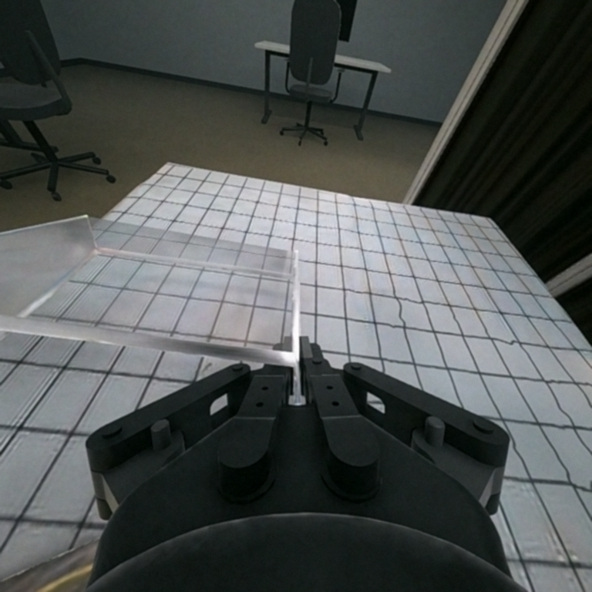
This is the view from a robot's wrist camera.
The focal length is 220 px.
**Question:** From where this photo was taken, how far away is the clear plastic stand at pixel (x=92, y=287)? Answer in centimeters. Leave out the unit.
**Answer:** 11.1

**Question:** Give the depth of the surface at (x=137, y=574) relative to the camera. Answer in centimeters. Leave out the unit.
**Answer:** 2.1

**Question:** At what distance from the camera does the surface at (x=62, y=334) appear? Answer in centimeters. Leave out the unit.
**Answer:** 8.2

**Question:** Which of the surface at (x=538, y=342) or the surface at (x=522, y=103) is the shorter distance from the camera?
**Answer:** surface at (x=538, y=342)

